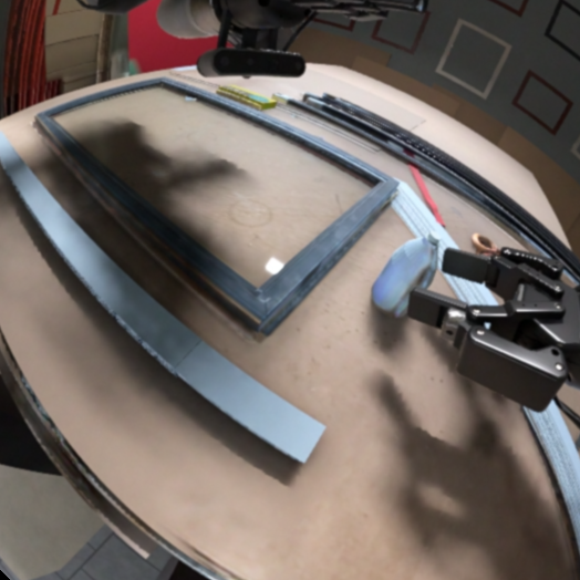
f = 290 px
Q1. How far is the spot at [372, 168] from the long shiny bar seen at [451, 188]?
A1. 17.8 cm

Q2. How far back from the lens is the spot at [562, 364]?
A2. 9.1 cm

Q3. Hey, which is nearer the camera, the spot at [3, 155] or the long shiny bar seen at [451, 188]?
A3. the spot at [3, 155]

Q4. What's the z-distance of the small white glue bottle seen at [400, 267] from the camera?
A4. 19.4 cm

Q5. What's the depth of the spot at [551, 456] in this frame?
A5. 15.3 cm

